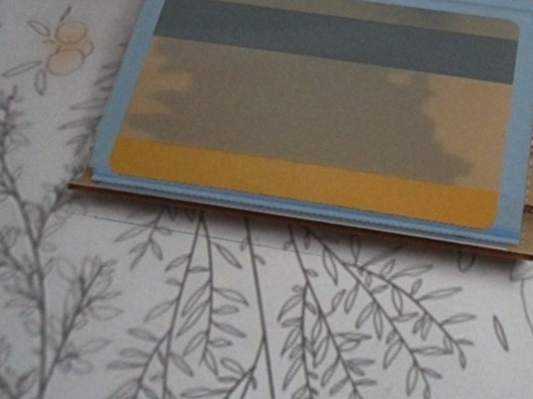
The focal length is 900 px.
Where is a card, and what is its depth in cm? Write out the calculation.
Position in the image: (312, 180)
Edge pixels: (111, 153), (496, 211)
Size in the image = √((496 − 111)² + (211 − 153)²) = 389 px
Physical size ≈ 8.5 cm
Distance = focal length × physical size ÷ size in the image = 900 × 8.5 ÷ 389 = 19.7 cm
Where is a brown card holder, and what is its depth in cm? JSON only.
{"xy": [405, 90], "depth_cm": 20.4}
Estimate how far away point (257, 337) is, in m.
0.183
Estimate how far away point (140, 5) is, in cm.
24.3
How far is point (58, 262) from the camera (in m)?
0.193
